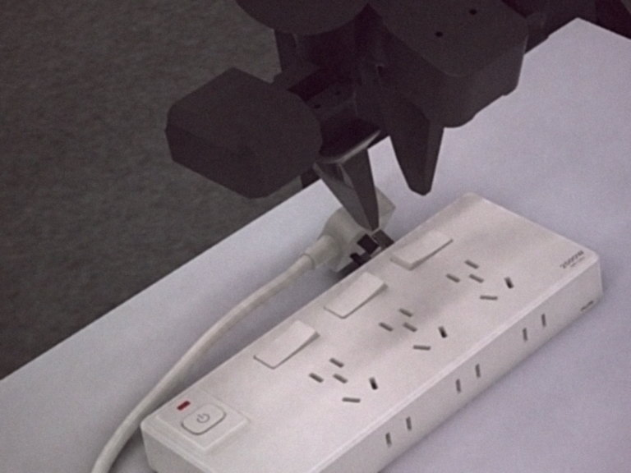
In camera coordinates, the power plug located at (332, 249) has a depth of 959 millimeters.
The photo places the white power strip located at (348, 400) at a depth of 871 millimeters.
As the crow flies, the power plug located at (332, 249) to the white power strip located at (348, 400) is 109 millimeters.
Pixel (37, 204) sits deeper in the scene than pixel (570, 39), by 1045 millimeters.
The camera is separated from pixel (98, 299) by 2015 millimeters.
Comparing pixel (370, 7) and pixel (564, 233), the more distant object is pixel (564, 233).
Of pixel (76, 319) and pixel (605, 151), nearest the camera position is pixel (605, 151).
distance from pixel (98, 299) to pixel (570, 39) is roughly 980 millimeters
